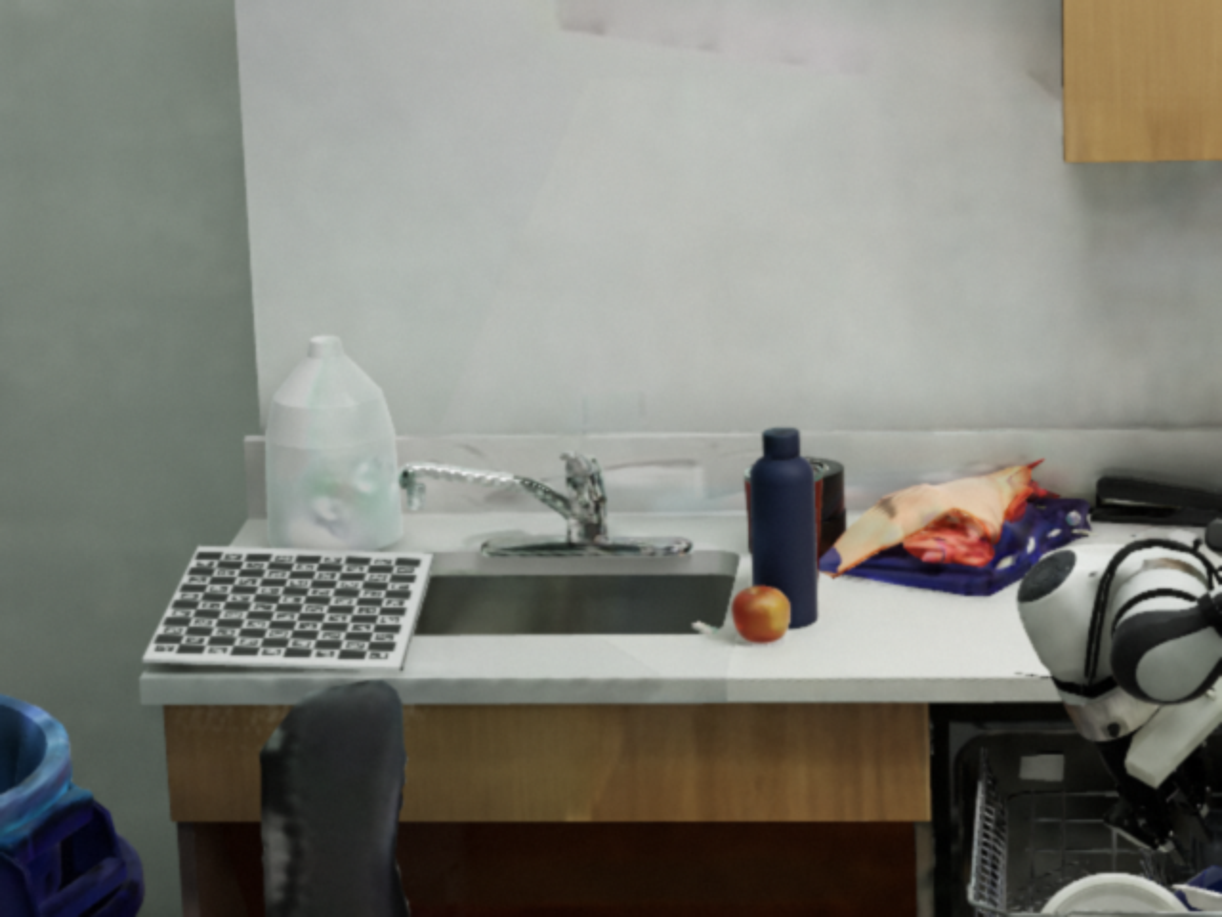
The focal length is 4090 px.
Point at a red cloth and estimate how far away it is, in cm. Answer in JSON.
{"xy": [932, 541], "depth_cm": 466.8}
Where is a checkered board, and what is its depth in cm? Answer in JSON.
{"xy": [294, 597], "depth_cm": 467.9}
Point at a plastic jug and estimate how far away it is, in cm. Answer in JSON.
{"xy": [327, 432], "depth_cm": 483.8}
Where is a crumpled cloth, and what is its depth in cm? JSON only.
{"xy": [879, 532], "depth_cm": 471.3}
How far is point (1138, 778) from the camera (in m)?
3.88
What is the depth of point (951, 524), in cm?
472.6
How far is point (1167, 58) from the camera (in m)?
4.43
